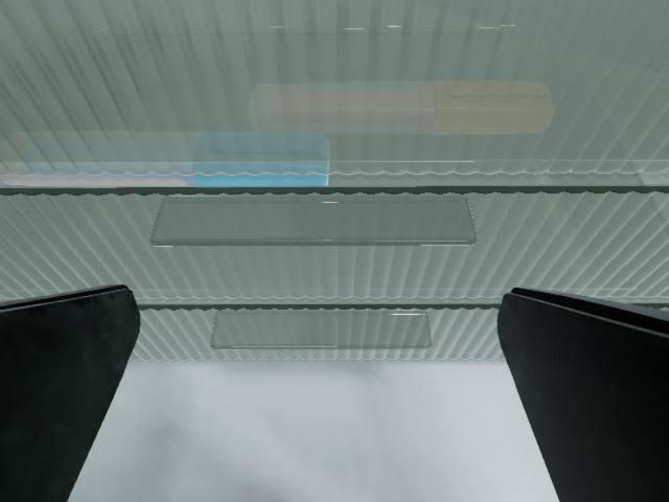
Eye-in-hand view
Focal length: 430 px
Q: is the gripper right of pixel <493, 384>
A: No.
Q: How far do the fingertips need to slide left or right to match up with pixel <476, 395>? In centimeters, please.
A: Right: 5.9 cm.
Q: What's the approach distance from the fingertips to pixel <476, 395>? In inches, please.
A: Roughly 0.6 in.
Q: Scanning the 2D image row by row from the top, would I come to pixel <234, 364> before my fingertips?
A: No.
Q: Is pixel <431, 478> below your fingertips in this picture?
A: Yes.
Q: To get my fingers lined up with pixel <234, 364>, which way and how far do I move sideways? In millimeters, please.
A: Left: 39 mm.
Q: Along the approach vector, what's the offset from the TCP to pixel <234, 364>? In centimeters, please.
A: Roughly 2.9 cm.
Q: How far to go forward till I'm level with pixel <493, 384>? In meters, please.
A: Roughly 0.020 m.
